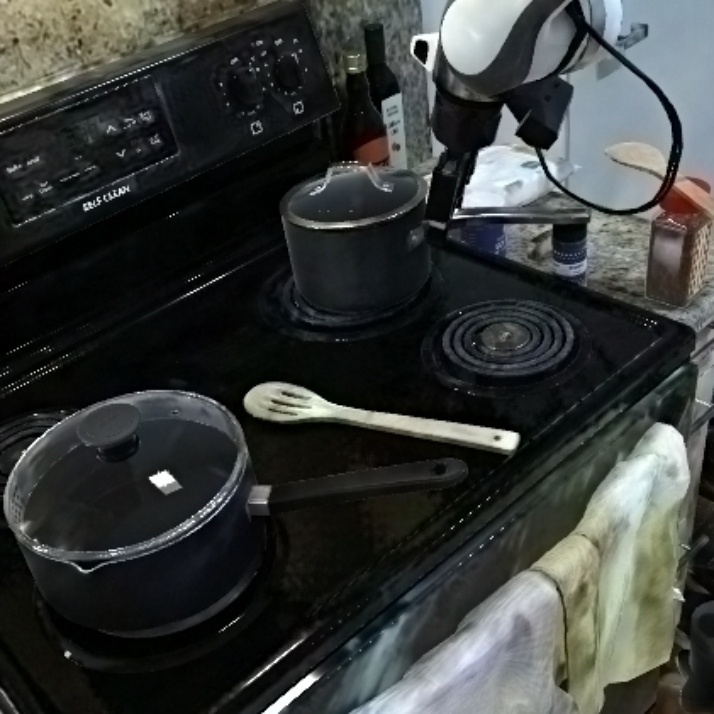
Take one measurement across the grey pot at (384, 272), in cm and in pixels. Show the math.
Physical span: about 16.9 cm
Edges: (292, 269), (430, 249)
Apparent span = sqrt((430 - 292)^2 + (269 - 249)^2) = 139 px
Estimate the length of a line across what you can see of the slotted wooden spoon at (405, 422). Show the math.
Physical span: about 29.9 cm
Edges: (245, 396), (518, 442)
Apparent span = sqrt((518 - 245)^2 + (442 - 396)^2) = 277 px
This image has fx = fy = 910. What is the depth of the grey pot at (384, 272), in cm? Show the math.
Distance = focal length * physical span / apparent span = 910 * 16.9 / 139 = 110.6 cm
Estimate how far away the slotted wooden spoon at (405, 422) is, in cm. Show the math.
Distance = focal length * physical span / apparent span = 910 * 29.9 / 277 = 98.2 cm
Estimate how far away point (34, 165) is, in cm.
102.0
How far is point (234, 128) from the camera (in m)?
1.17
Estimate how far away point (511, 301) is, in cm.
108.6
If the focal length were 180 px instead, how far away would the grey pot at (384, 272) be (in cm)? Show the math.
Distance = focal length * physical span / apparent span = 180 * 16.9 / 139 = 21.9 cm
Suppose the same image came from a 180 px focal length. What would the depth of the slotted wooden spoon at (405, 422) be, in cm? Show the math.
Distance = focal length * physical span / apparent span = 180 * 29.9 / 277 = 19.4 cm
